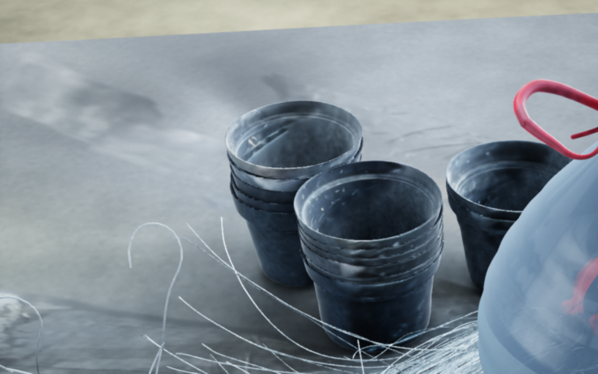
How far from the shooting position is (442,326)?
1348 millimetres

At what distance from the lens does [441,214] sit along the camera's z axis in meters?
1.28

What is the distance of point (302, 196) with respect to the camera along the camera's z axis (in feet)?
4.35

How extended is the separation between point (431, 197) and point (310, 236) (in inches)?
5.36

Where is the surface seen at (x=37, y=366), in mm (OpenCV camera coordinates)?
(-137, 94, 679)

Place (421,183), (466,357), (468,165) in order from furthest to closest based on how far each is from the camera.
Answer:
(468,165) → (421,183) → (466,357)

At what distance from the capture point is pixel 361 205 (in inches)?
53.98

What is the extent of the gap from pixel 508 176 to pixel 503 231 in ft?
0.43

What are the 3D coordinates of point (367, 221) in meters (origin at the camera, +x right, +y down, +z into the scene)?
(0.072, 0.037, 1.378)

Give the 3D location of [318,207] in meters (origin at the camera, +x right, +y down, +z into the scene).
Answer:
(0.020, 0.022, 1.345)

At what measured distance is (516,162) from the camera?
1431 millimetres

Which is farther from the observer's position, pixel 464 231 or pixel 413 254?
pixel 464 231

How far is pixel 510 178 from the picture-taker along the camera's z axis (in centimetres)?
143.6

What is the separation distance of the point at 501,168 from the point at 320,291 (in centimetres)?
26.4

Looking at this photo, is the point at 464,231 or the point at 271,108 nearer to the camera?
the point at 464,231

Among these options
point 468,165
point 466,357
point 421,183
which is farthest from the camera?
point 468,165

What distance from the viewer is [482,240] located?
1349 millimetres

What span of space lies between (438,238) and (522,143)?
0.20 m

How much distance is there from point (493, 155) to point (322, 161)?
19.4 cm

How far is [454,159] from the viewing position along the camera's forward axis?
1.40m

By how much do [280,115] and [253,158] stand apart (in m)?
0.06

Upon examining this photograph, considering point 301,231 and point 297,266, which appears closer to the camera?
point 301,231

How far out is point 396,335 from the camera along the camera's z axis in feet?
4.33
